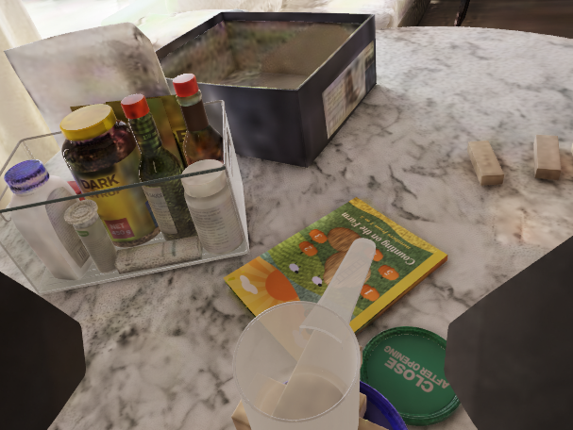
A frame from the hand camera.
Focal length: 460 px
Query: What distance separates pixel (114, 356) from the camera? Round it. Tell me briefly.
Result: The range from the camera to pixel (114, 356) is 45 cm.
Query: Between the wooden block near (547, 147) and the condiment caddy near (45, 235), which is further from where the shot was taken? Answer in a sentence.
Result: Measured from the camera, the farther of the condiment caddy near (45, 235) and the wooden block near (547, 147) is the wooden block.
Query: How much distance separates the camera from the measuring spoon near (301, 425)? Round it. Answer in a sentence.
Result: The distance from the camera to the measuring spoon near (301, 425) is 15 cm.
Query: Is it the case that pixel (206, 364) is closer to the camera than pixel (527, 178)? Return a boolean.
Result: True
Query: Is it pixel (364, 223) or pixel (432, 66) that's closer to the camera? Answer in a sentence.
Result: In this photo, of pixel (364, 223) and pixel (432, 66), the one closer to the camera is pixel (364, 223).
